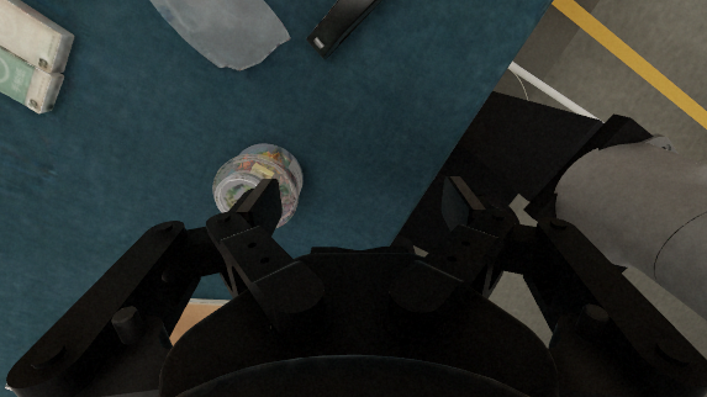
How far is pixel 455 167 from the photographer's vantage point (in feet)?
3.48

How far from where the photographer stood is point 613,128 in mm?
364

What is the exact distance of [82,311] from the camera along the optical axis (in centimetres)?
7.3

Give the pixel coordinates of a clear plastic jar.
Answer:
[299,175]

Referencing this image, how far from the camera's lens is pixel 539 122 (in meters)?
0.48

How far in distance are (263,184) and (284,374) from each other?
117mm

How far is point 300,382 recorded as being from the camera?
0.03 metres

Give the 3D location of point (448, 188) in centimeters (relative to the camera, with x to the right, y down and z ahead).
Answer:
(4.7, -0.5, 14.0)

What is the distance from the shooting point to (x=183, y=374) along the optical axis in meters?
0.06

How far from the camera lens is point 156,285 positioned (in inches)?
3.46

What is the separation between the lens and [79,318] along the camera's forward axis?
71 millimetres

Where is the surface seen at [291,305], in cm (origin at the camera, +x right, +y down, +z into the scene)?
(-1.2, 2.2, 6.2)

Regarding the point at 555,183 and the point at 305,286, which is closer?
the point at 305,286

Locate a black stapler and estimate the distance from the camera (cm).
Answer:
(323, 41), 30.5 cm

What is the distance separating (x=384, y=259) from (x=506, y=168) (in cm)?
49.8

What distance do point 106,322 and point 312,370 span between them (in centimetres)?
6.5

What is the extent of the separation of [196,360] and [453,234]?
0.232 feet

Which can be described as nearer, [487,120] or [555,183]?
[555,183]

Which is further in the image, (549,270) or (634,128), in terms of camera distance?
(634,128)
